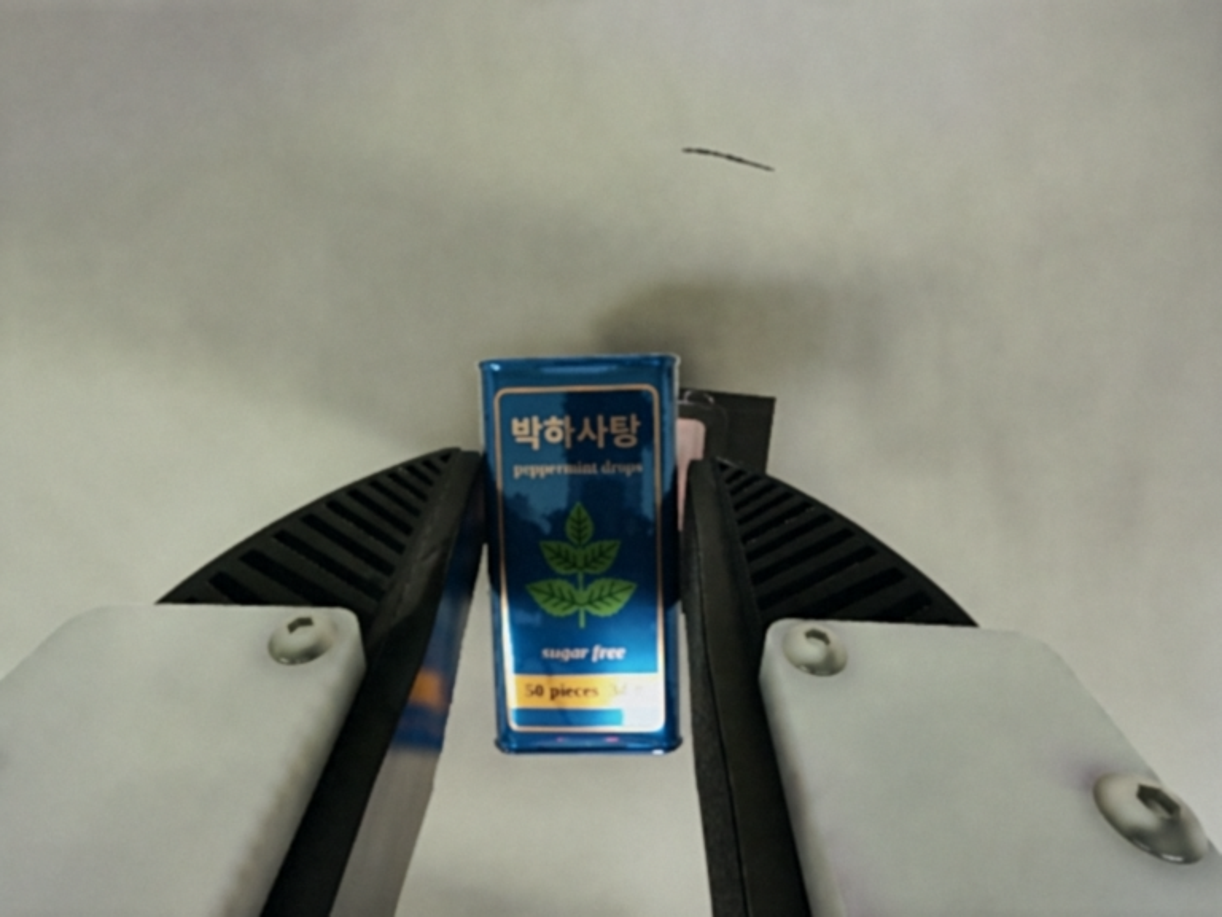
Operator: The blue box less wide than 80 mm?
(A) Yes
(B) No
Robot: (A) Yes
Operator: From the image, estimate how long the blue box really is.
(A) 78 mm
(B) 45 mm
Robot: (A) 78 mm
Operator: In this picture, how far from the camera is the blue box?
(A) 461 mm
(B) 224 mm
(C) 53 mm
(D) 109 mm
Robot: (D) 109 mm
